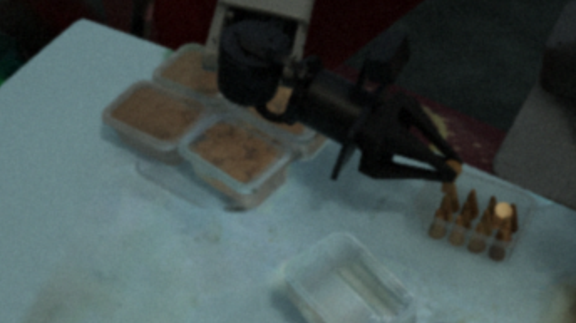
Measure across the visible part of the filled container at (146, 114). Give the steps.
True size ≈ 7.8 cm
Edge pixels: (137, 149), (168, 89)
Apparent size = √((168 - 137)² + (149 - 89)²) = 68 px
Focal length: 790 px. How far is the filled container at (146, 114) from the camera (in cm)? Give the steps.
Distance = focal length × true size / apparent size = 790 × 7.8 / 68 = 90.6 cm
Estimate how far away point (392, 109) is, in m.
0.704
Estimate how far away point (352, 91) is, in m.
0.711
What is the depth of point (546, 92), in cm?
157.4
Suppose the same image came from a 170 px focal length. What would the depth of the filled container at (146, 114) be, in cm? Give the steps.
Distance = focal length × true size / apparent size = 170 × 7.8 / 68 = 19.5 cm
